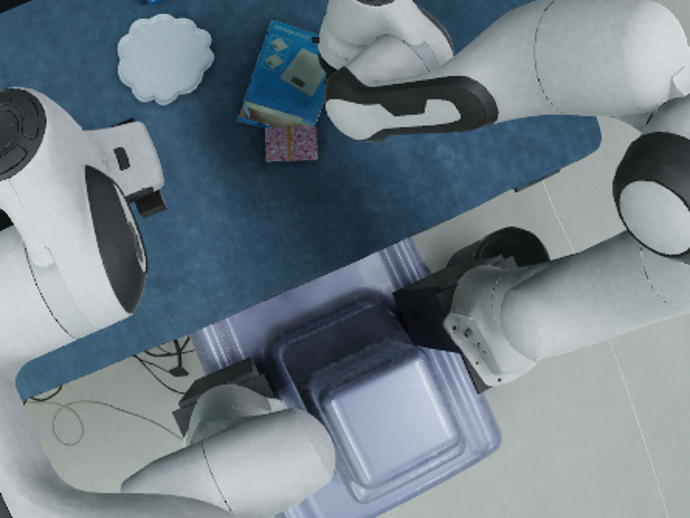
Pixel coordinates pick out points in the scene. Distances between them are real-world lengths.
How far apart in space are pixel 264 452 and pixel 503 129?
2.565 feet

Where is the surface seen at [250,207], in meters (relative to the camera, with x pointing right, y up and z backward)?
(-0.163, 0.088, -0.962)

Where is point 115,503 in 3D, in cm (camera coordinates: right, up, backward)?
(-12.8, -13.9, -28.2)

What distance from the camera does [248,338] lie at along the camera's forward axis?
1.29m

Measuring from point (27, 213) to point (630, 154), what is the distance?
418 millimetres

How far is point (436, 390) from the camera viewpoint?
3.149 ft

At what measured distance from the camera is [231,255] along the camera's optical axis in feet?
3.11

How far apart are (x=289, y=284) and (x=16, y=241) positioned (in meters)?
0.64

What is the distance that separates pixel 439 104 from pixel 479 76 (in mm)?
54

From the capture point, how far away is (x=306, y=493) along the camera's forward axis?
0.57m

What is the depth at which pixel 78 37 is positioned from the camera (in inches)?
36.65

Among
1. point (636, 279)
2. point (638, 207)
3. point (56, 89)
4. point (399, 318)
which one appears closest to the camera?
point (638, 207)

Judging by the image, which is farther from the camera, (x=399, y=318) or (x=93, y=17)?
(x=399, y=318)

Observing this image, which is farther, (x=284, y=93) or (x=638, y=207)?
(x=284, y=93)

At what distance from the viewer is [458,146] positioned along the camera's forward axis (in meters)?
1.04

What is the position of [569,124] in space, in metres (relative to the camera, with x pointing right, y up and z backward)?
(0.469, 0.273, -1.090)

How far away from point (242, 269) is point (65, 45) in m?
0.54

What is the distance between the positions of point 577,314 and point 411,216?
45.7cm

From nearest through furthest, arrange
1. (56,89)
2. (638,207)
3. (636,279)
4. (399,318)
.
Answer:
1. (638,207)
2. (636,279)
3. (56,89)
4. (399,318)

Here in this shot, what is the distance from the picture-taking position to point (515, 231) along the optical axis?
1.52m

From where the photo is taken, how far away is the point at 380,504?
4.270ft

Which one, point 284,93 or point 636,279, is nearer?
point 636,279

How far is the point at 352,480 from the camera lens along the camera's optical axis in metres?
0.99
